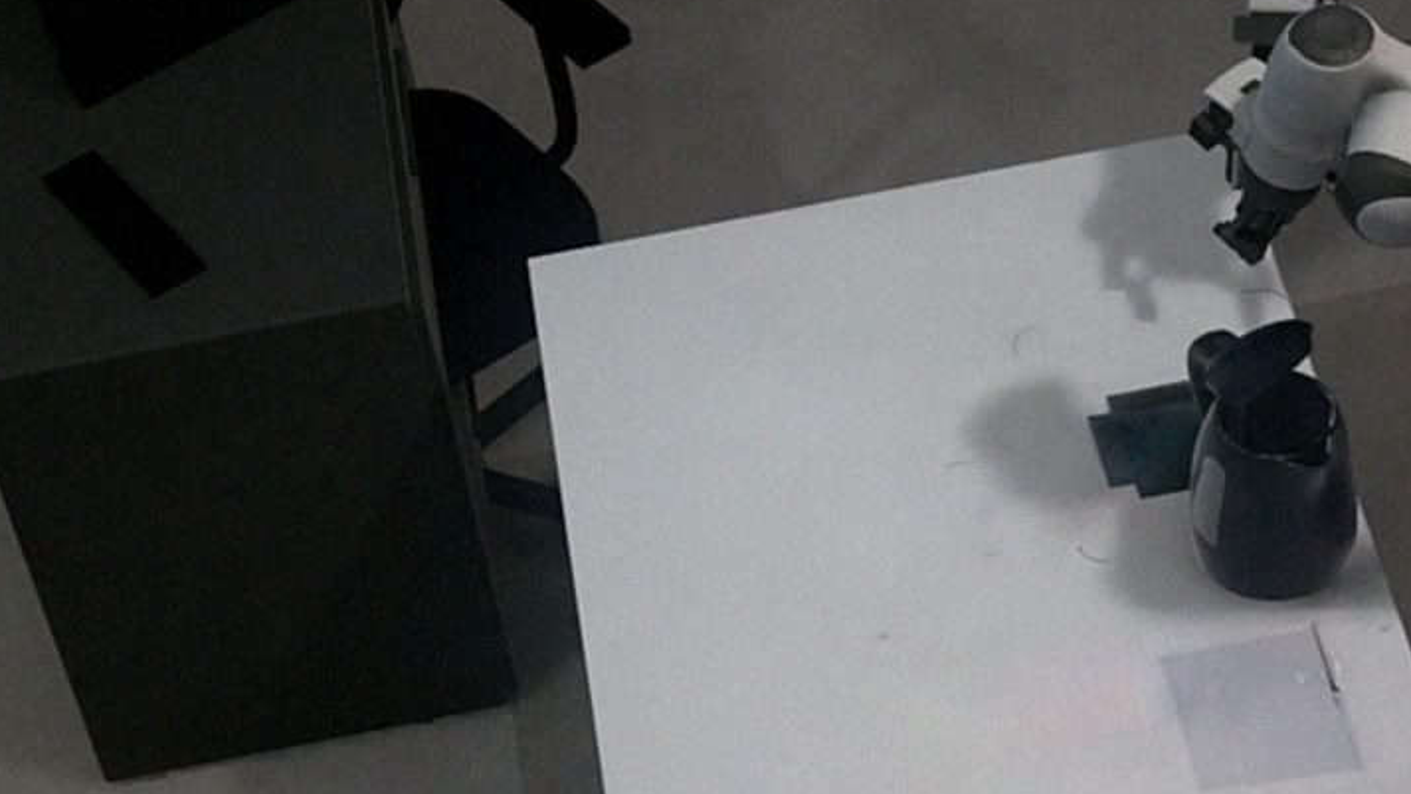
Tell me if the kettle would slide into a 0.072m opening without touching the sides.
No
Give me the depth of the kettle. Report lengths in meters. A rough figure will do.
3.8m
